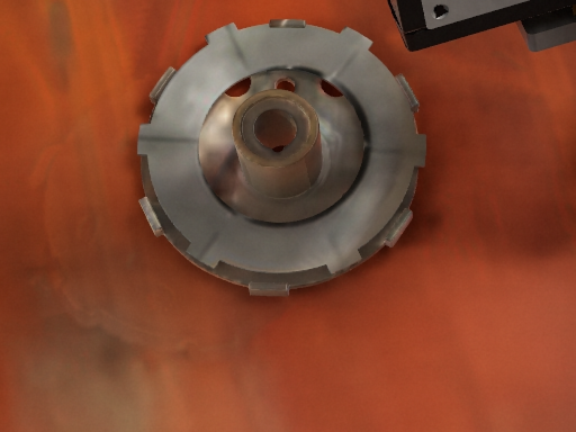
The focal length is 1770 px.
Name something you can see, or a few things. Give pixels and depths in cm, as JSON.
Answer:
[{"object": "steel clutch ring", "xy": [179, 140], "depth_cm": 55.8}, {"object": "grey round plate", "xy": [244, 120], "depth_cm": 53.1}]

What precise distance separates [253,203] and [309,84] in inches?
1.71

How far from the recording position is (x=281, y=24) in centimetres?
56.8

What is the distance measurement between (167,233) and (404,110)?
0.275 ft

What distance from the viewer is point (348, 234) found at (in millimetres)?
544

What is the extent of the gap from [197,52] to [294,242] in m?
0.07

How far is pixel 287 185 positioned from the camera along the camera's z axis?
540mm

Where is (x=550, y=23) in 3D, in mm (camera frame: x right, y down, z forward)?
(68, -50, 459)

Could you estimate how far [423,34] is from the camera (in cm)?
44.6

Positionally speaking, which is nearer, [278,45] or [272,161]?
[272,161]

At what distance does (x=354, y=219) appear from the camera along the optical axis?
54.5 centimetres

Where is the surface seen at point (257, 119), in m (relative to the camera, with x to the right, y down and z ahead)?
(-0.009, -0.029, 0.532)

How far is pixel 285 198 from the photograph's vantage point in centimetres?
55.1

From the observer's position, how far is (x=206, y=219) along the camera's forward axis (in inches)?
21.60

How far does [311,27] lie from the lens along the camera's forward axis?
1.865ft

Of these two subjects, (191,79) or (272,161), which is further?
(191,79)

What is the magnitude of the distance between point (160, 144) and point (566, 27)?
0.502 feet
